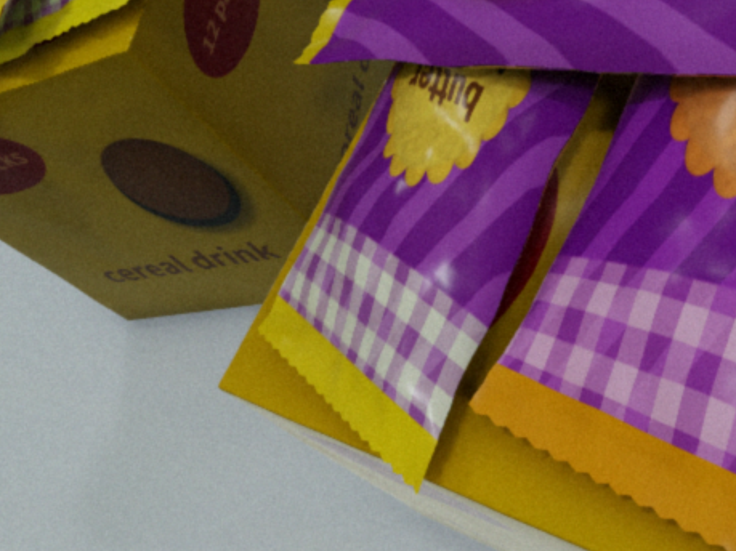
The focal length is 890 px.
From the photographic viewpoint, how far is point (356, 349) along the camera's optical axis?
206 mm

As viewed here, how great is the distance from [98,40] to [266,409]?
14.0cm

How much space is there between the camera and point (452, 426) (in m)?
0.200

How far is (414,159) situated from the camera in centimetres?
21.3

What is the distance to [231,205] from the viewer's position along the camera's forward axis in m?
0.351

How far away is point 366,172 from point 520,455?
8.0 cm

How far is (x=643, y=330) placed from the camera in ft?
0.556

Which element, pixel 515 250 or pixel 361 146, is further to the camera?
pixel 361 146

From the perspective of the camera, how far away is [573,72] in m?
0.212

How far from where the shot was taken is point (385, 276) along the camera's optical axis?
0.678 feet

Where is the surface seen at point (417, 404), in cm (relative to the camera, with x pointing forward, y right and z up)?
(19.1, 1.1, -2.8)

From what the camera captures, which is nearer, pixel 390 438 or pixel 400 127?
pixel 390 438

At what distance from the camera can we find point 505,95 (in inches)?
8.40

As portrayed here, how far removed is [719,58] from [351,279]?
9.3 centimetres

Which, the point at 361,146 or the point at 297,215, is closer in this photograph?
the point at 361,146

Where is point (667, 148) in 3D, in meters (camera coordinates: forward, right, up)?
(0.182, 0.061, 0.026)

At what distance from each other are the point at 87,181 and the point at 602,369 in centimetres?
24.4

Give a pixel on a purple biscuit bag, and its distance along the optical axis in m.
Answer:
(404, 298), 0.202 m
